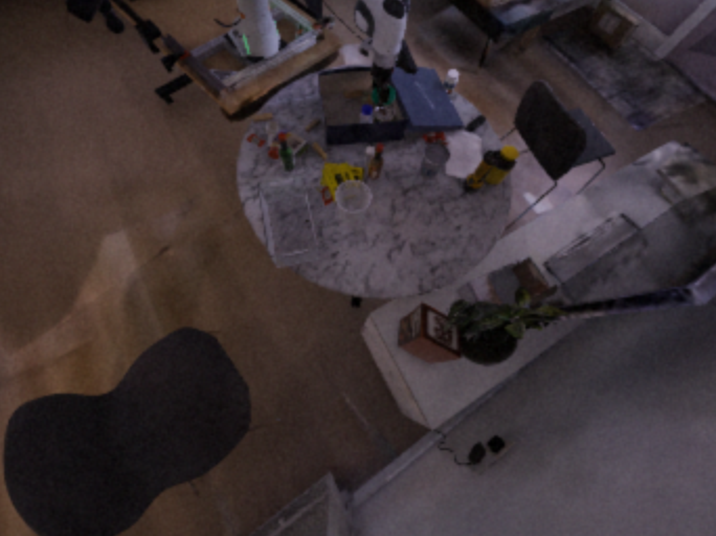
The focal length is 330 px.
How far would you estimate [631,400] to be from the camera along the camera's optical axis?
0.900m

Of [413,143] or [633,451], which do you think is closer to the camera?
[633,451]

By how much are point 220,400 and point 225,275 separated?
0.763 meters

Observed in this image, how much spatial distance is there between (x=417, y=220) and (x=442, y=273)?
7.99 inches

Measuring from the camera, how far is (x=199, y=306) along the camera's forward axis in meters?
1.783

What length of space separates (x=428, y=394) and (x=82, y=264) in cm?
186.0

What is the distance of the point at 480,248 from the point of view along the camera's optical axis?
3.791 ft

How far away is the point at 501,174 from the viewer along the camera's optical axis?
3.797 ft

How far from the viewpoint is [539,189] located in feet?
6.934

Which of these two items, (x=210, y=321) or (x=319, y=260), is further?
(x=210, y=321)

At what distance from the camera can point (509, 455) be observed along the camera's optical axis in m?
1.060

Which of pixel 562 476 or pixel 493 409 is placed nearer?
pixel 562 476

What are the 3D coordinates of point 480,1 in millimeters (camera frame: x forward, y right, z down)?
(2042, 852, -1858)

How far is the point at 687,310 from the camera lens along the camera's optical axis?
1117mm

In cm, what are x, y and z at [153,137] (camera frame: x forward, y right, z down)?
(205.5, -130.8, -85.8)

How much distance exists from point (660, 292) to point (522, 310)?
26.9 cm

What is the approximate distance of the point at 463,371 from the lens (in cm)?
117.2
